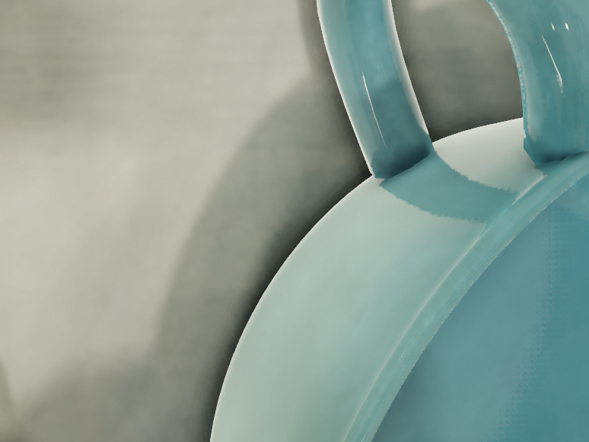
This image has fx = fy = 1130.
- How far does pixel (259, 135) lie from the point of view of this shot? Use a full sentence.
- Pixel (259, 135) appears at a camera distance of 124 millimeters.
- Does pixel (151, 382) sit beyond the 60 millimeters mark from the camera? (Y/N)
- Y
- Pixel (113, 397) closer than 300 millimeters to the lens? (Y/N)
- Y
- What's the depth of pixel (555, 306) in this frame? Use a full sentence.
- In this image, the depth of pixel (555, 306) is roughly 150 millimeters.
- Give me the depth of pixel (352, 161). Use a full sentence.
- Measured from the camera, pixel (352, 161) is 132 millimeters away.
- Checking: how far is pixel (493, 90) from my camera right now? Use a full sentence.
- The image puts pixel (493, 90) at a depth of 139 millimeters.
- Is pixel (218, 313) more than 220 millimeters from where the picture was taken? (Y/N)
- N
